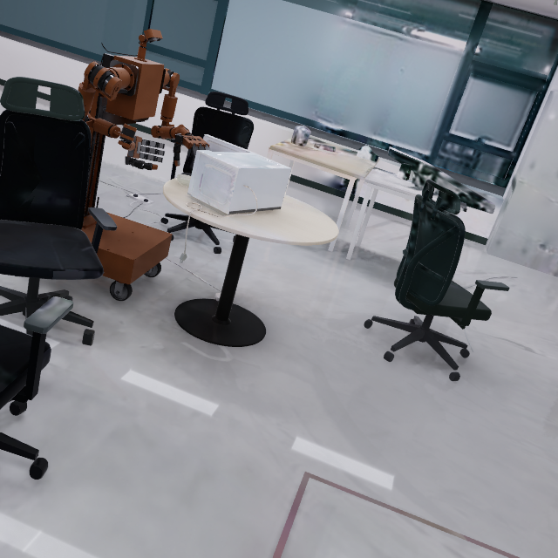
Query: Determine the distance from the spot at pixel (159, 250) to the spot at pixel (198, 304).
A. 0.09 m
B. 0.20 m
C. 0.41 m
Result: C
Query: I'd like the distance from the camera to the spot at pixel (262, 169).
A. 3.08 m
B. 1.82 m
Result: A
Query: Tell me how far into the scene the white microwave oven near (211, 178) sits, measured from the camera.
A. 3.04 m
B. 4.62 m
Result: A
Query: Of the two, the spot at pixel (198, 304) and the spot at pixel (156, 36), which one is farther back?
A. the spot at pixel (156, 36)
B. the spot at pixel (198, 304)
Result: B
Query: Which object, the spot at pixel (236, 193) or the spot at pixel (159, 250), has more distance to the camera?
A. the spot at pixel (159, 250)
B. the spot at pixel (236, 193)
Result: A
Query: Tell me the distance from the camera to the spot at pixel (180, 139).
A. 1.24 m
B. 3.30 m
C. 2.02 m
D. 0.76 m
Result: B
